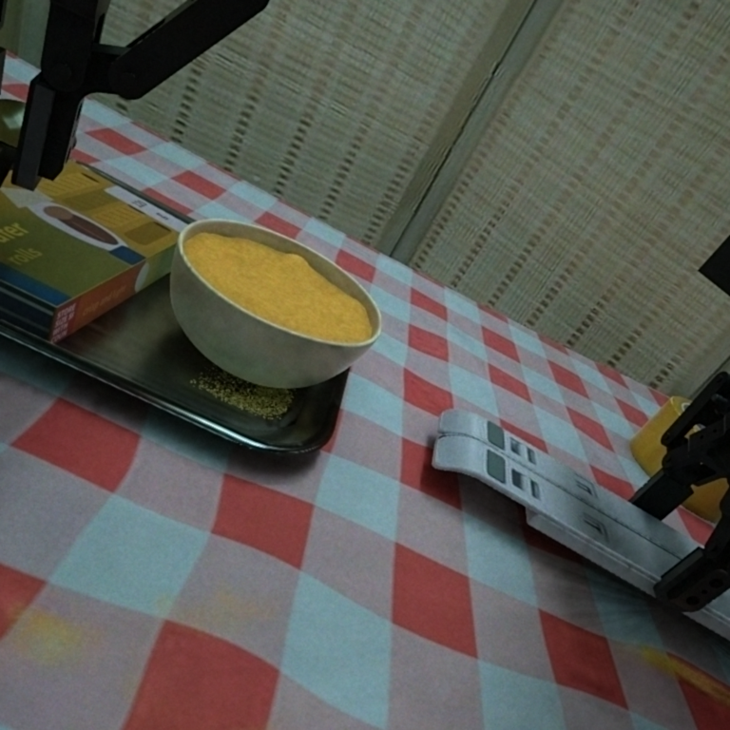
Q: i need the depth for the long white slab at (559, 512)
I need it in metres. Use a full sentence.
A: The long white slab at (559, 512) appears at a camera distance of 0.299 meters.
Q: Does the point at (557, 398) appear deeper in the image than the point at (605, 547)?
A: Yes
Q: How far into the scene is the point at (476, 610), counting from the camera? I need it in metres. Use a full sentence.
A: The z-distance from the camera to the point at (476, 610) is 0.251 meters.
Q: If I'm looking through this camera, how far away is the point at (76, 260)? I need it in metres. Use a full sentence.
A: The point at (76, 260) lies at roughly 0.273 meters from the camera.
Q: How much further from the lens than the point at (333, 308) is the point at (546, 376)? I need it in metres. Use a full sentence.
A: The difference in camera distance, the point at (546, 376) minus the point at (333, 308), is 0.230 meters.
